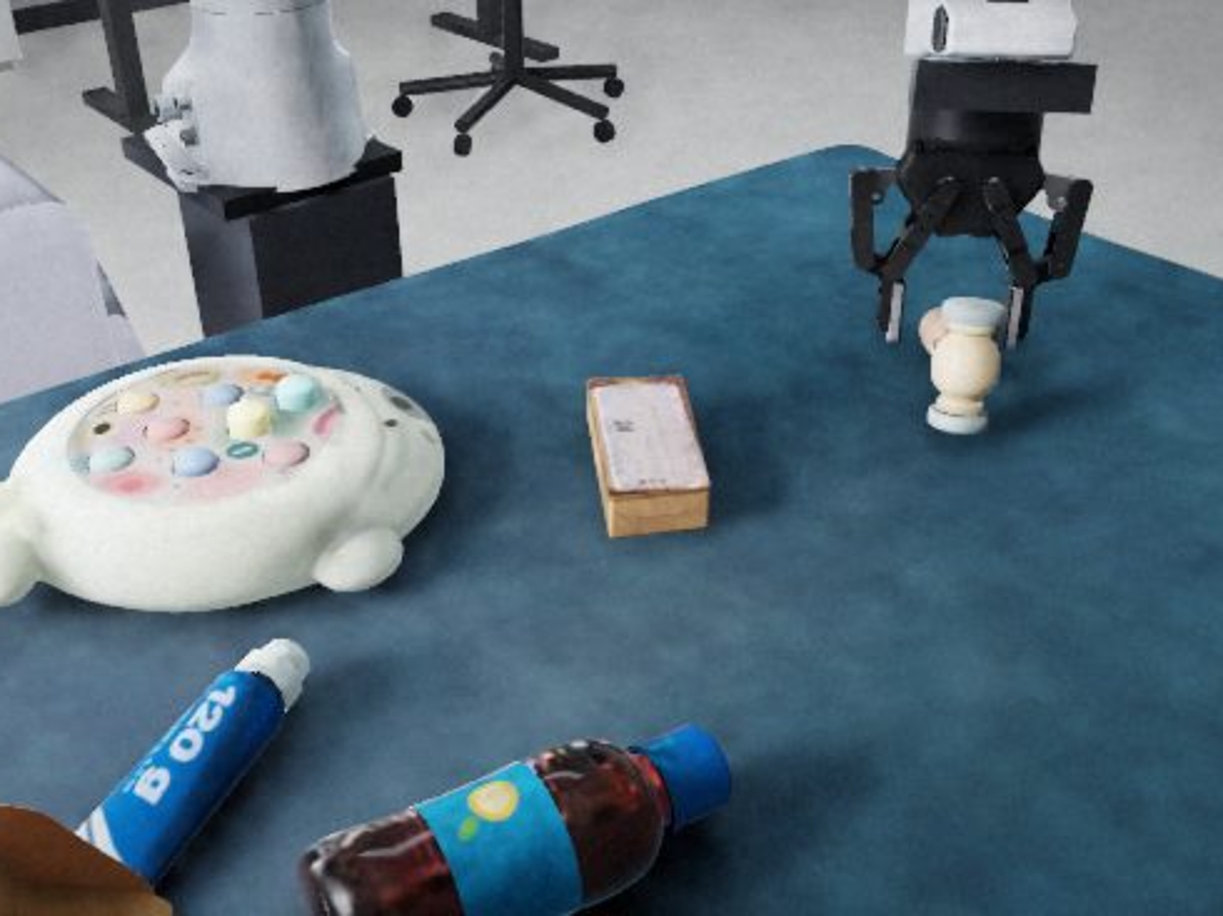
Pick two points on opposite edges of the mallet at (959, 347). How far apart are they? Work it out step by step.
True span ~ 7.6 cm
Edge pixels: (952, 433), (964, 297)
Span in the image = sqrt((964 - 952)**2 + (433 - 297)**2) = 137 px
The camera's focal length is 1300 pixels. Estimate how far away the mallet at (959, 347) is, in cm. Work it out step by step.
Distance = focal length * true span / span in the image = 1300 * 7.6 / 137 = 72.1 cm
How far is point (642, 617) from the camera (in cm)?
61.3
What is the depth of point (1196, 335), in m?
0.831
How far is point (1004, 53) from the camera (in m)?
0.668
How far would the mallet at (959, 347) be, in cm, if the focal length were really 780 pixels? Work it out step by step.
Distance = focal length * true span / span in the image = 780 * 7.6 / 137 = 43.3 cm
